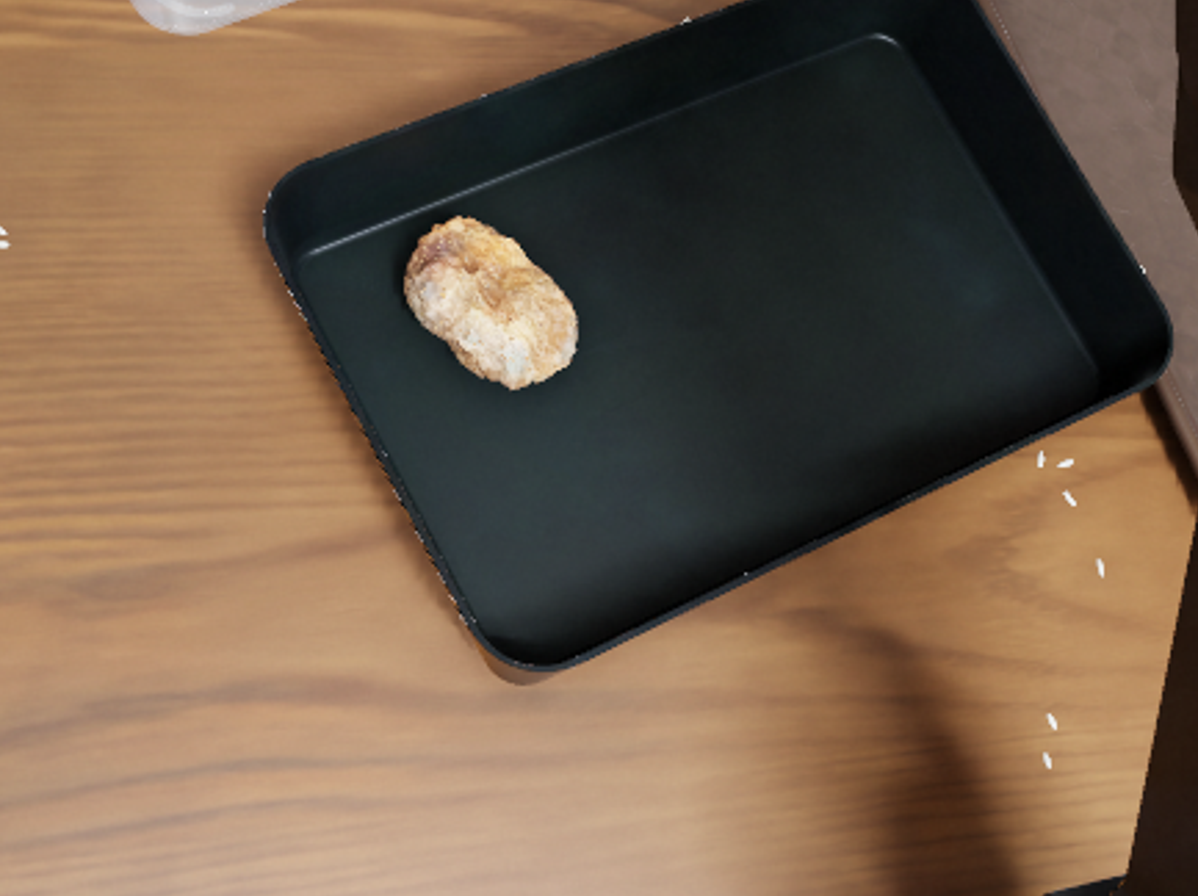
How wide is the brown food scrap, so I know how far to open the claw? Around 39 mm
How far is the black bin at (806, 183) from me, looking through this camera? Around 626 mm
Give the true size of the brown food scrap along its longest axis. Around 61 mm
